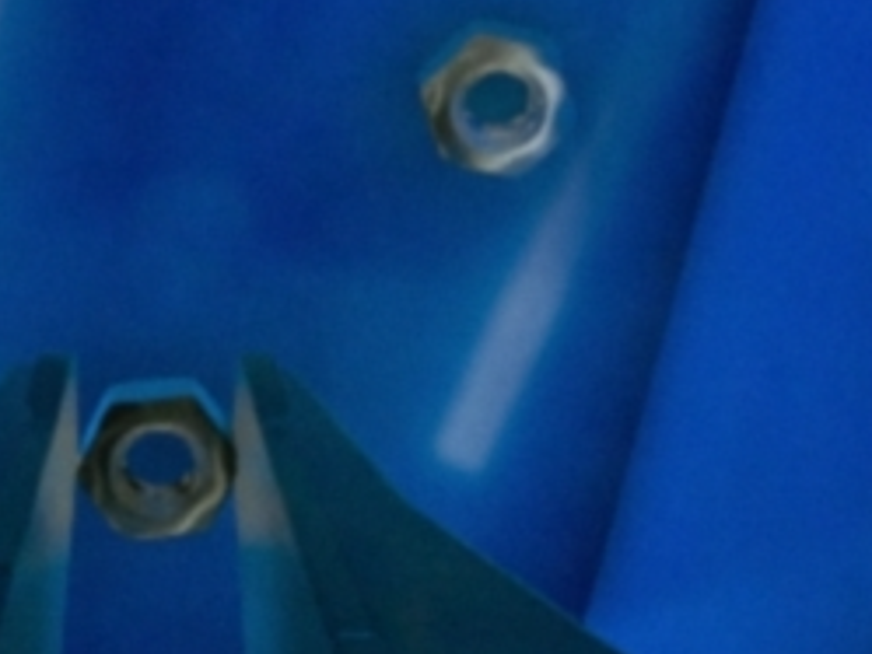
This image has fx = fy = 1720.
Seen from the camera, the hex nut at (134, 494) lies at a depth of 14.6 centimetres.
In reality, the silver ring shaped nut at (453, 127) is 1.3 centimetres wide.
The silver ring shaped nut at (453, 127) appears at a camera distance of 15.2 centimetres.
